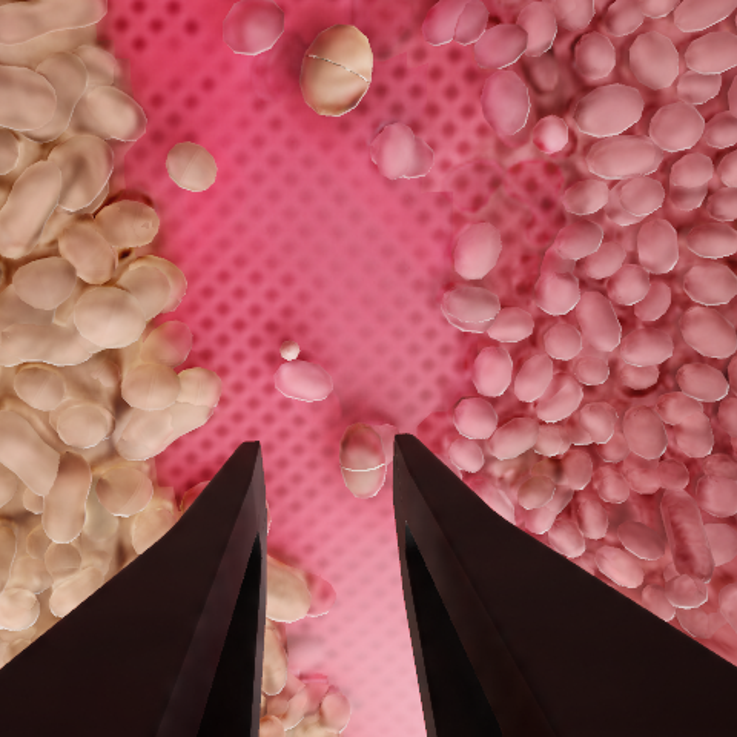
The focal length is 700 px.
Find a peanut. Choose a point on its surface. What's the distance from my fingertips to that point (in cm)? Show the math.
Where the fingertips would meet: pixel (328, 466), depth ≈ 11.7 cm
Peanut: pixel (361, 436), depth ≈ 17.8 cm
Ahead = object depth - fingertip depth = 17.8 - 11.7 = 6.1 cm
Right of the fingertips ≈ 1.1 cm
Down from the fingertips ≈ 0.1 cm
Total distance = √(ahead² + right² + down²) = √(6.1² + 1.1² + 0.1²) = 6.2 cm
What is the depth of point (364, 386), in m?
0.188
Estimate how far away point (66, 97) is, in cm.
15.6
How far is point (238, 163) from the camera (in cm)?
17.5
